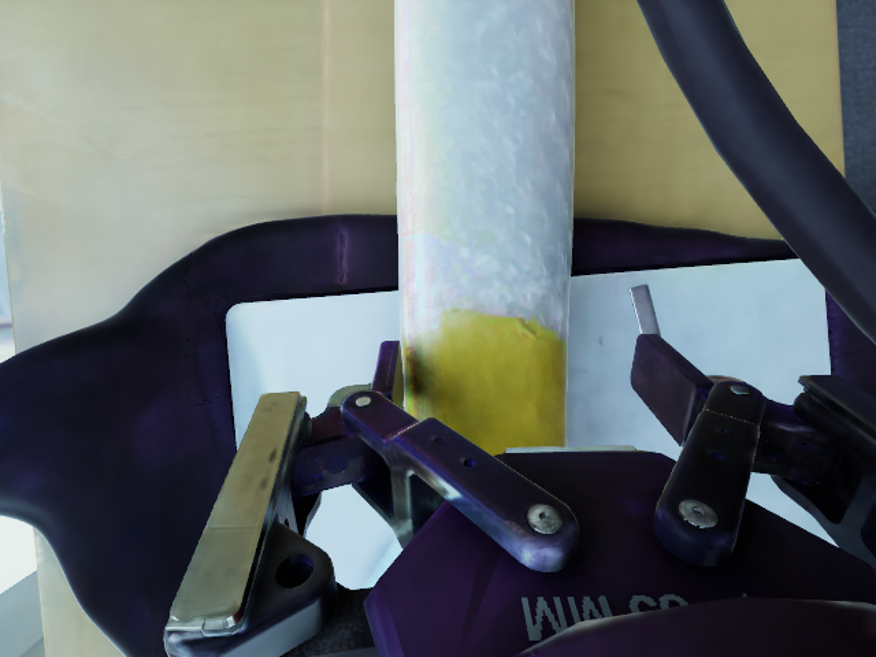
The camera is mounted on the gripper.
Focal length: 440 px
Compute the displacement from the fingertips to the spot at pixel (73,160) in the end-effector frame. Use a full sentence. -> To bring the fingertips to the spot at pixel (73,160), the gripper must move 218 mm left, 65 mm up and 93 mm forward.
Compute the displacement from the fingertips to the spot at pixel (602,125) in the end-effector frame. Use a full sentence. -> To bring the fingertips to the spot at pixel (602,125), the gripper must move 64 mm right, 82 mm up and 108 mm forward.
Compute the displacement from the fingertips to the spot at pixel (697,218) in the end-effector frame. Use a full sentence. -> To bring the fingertips to the spot at pixel (697,218), the gripper must move 118 mm right, 35 mm up and 90 mm forward.
